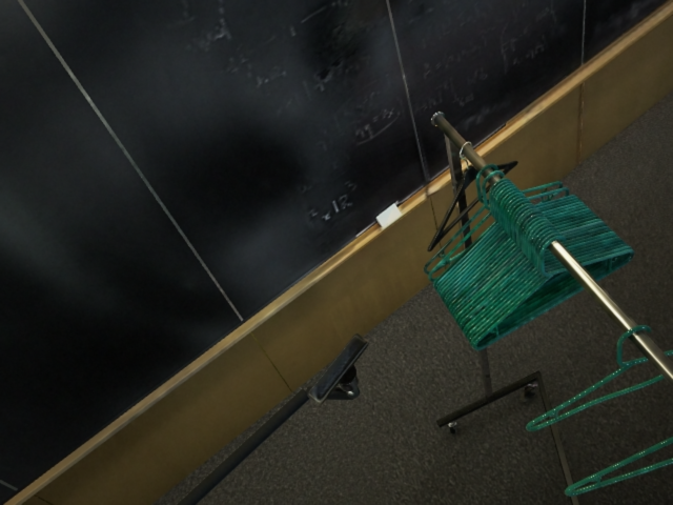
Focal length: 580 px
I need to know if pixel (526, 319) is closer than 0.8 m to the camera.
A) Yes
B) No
B
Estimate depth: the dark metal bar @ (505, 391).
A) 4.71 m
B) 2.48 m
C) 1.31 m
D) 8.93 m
B
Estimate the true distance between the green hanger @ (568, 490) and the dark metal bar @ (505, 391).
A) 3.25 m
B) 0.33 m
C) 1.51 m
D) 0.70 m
C
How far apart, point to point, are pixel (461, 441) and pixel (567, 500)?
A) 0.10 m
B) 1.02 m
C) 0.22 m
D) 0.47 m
D
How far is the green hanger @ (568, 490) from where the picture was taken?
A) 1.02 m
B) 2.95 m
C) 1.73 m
A
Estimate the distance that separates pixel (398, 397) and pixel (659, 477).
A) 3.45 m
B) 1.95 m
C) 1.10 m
C
